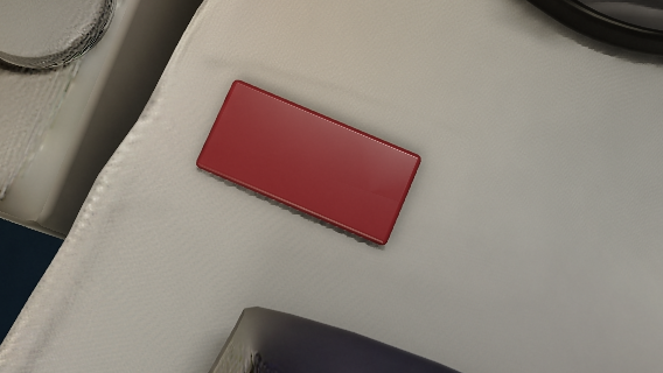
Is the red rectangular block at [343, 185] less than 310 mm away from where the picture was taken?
no
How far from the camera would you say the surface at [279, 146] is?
610 mm
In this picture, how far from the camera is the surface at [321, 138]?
611 mm
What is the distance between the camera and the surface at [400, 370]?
531 mm
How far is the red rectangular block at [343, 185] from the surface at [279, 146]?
55 mm
